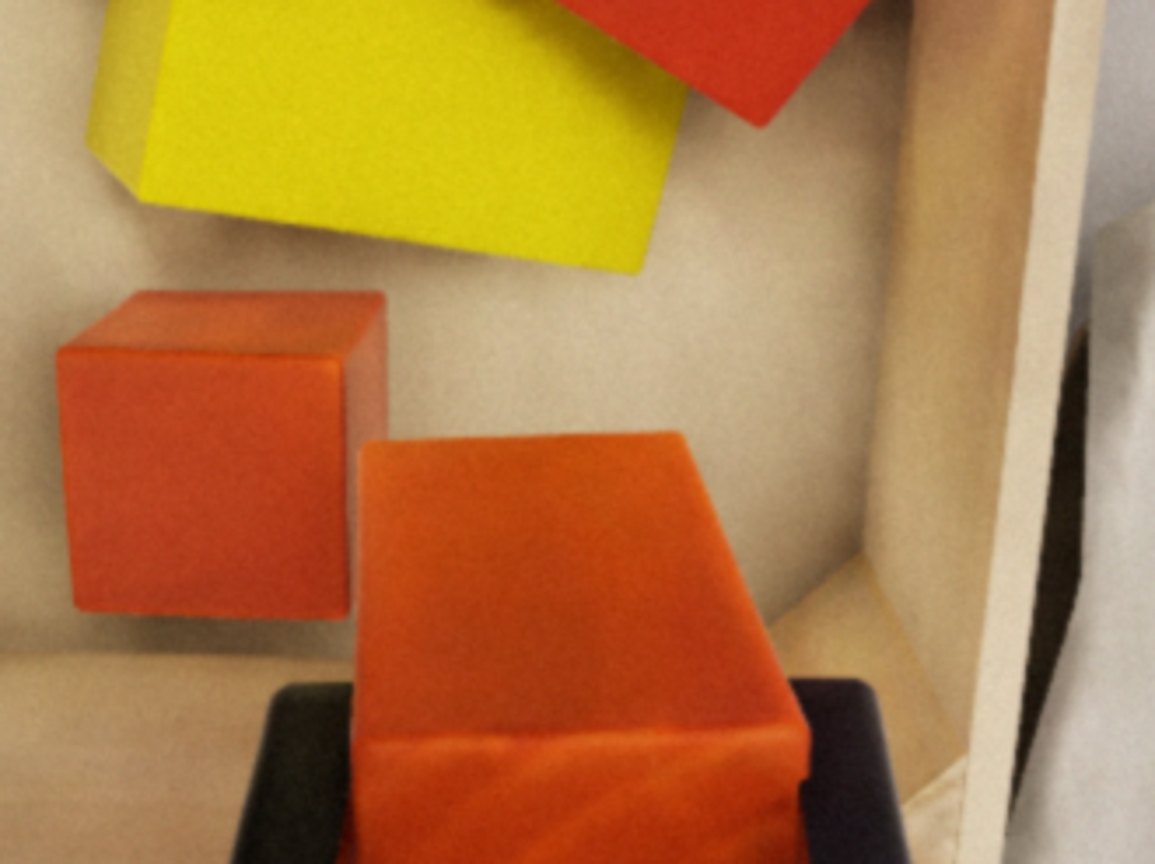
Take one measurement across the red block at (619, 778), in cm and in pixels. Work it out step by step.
Actual size ≈ 2.8 cm
Opposite edges: (353, 787), (807, 773)
Size in pixels = √((807 - 353)² + (787 - 773)²) = 454 px
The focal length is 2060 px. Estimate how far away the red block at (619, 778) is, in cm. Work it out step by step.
Depth = focal length · actual size / size in pixels = 2060 · 2.8 / 454 = 12.7 cm
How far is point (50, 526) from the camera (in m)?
0.245
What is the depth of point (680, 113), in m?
0.231
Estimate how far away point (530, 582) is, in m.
0.149
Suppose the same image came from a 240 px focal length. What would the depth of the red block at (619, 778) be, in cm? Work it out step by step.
Depth = focal length · actual size / size in pixels = 240 · 2.8 / 454 = 1.5 cm
